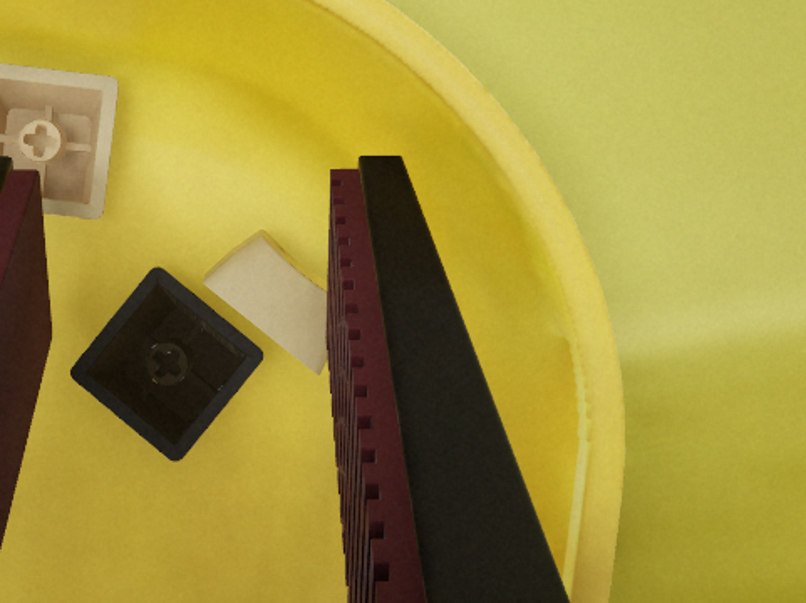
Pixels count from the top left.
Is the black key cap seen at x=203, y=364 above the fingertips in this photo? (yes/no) no
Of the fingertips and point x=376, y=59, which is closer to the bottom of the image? the fingertips
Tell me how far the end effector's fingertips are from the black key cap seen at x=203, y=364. 34 mm
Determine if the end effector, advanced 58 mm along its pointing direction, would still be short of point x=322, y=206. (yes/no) no
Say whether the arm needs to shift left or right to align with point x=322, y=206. right
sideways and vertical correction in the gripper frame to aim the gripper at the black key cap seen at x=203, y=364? 1 mm right; 27 mm down
